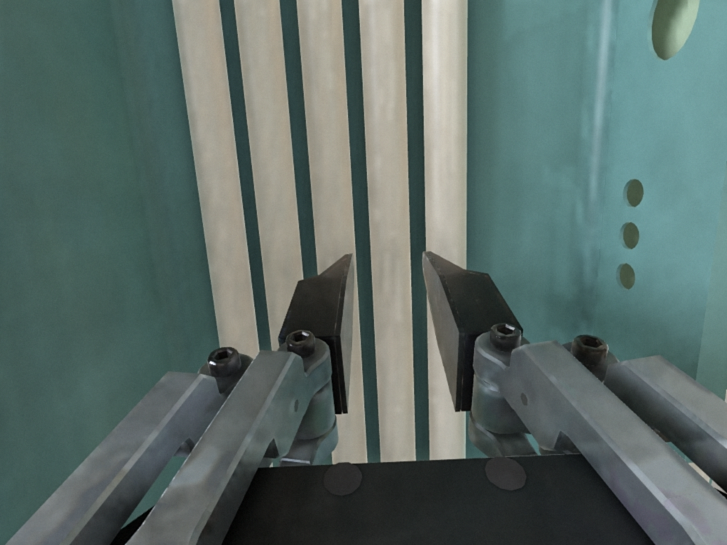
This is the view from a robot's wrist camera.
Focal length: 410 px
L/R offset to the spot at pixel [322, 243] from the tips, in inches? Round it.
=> Left by 1 inch.
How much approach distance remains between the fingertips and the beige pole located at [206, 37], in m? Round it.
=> 0.04 metres.
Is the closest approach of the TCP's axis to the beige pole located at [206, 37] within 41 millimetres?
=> No.
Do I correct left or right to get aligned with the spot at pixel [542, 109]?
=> Right.
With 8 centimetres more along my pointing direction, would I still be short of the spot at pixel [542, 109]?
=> No.
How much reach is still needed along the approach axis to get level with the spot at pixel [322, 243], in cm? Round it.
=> 2 centimetres.
